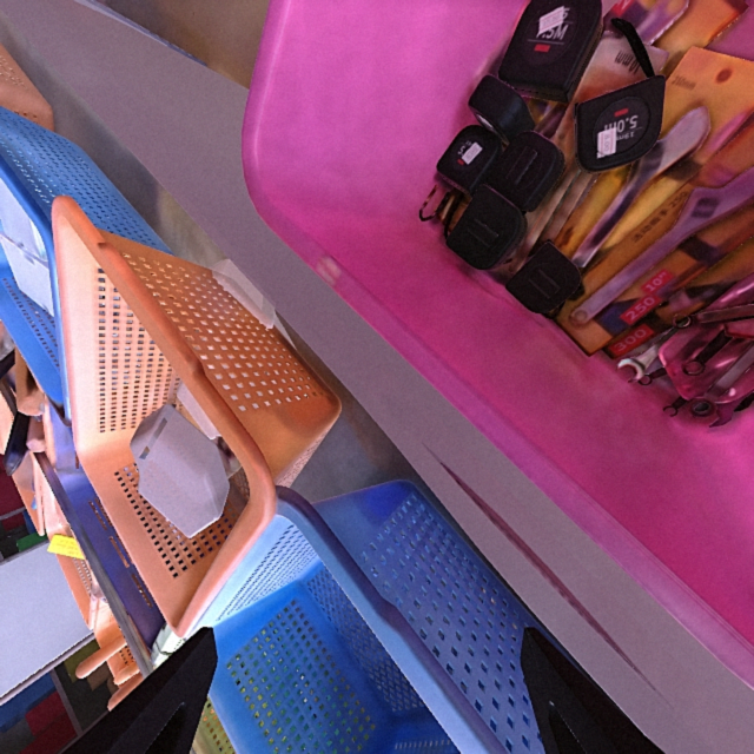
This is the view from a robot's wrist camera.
What's the planar correction from the current tool axis to the orange basket located at (278, 428)?
=> Left 6.1 centimetres; up 1.7 centimetres.
Is the target, the blue mesh basket located at (328, 521), left or right of where the fingers are?
=> Left.
Give the distance from the end effector fingertips to the surface at (496, 390).
=> 16.8 centimetres.
left or right of the gripper, the wrench pack located at (641, 266)?
=> Right.
